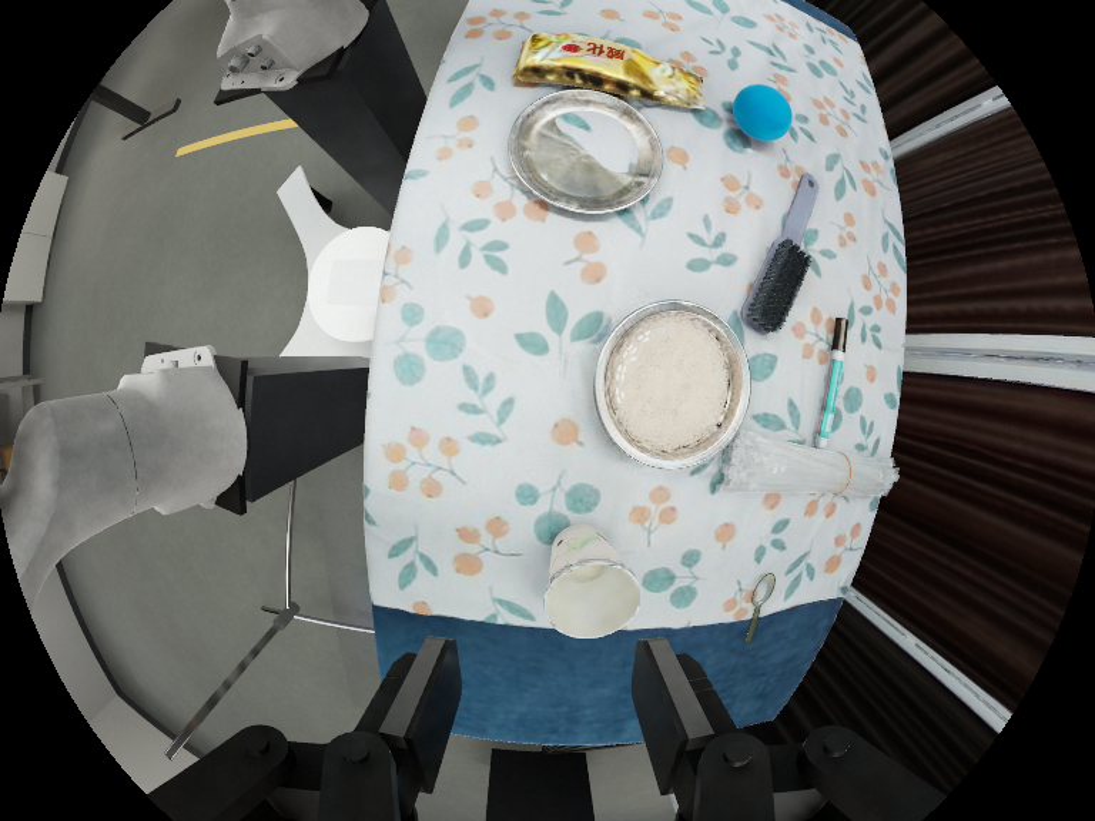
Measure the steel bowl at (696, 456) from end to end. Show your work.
Physical span ≈ 13.4 cm
Edge pixels: (672, 299), (672, 470)
Span in pixels = 470 − 299 = 171 px
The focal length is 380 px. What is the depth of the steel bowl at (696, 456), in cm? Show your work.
Depth = focal length × physical span ÷ span in pixels = 380 × 13.4 ÷ 171 = 29.8 cm
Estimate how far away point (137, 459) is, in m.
0.174
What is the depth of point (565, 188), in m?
0.296
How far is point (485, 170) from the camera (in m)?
0.291
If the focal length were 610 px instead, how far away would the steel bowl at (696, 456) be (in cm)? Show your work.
Depth = focal length × physical span ÷ span in pixels = 610 × 13.4 ÷ 171 = 47.8 cm
